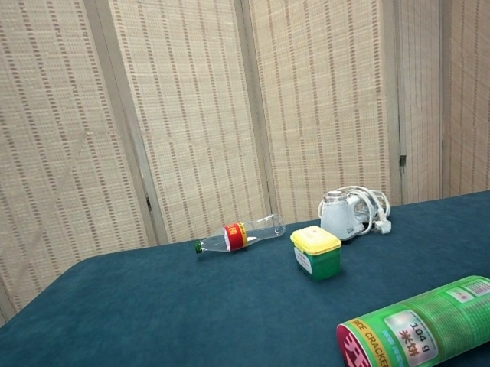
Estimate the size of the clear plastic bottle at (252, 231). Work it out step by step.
Actual span: about 21.6 cm
Opposite edges: (199, 246), (283, 223)
Apparent span = sqrt((283 - 199)^2 + (246 - 223)^2) = 87 px
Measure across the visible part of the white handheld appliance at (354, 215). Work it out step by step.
Actual span: about 12.4 cm
Opposite edges: (349, 186), (358, 234)
Apparent span = sqrt((358 - 349)^2 + (234 - 186)^2) = 49 px
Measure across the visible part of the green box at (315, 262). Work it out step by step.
Actual span: about 8.5 cm
Opposite edges: (296, 260), (339, 265)
Apparent span = sqrt((339 - 296)^2 + (265 - 260)^2) = 43 px
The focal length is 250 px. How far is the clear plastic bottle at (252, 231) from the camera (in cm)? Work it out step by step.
Distance from the camera = focal length * actual span / apparent span = 250 * 21.6 / 87 = 62.1 cm
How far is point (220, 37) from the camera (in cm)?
87.9
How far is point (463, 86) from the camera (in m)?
1.04
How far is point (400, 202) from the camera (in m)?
0.81
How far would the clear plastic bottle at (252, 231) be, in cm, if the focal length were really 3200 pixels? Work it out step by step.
Distance from the camera = focal length * actual span / apparent span = 3200 * 21.6 / 87 = 794.5 cm
